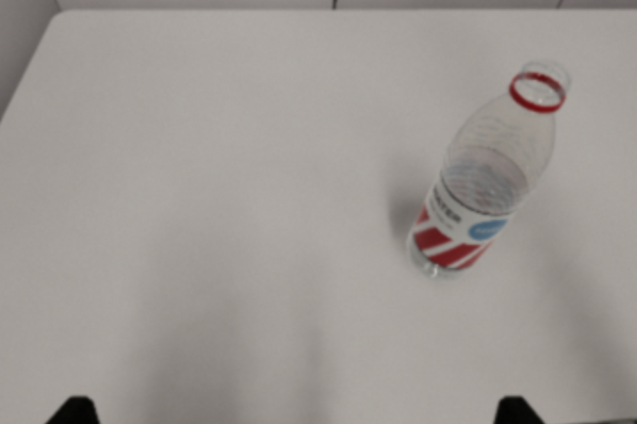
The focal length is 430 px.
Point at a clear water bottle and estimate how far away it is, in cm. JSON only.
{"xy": [517, 139], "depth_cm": 25.6}
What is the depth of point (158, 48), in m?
0.593
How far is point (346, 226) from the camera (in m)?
0.435
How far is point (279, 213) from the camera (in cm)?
44.0
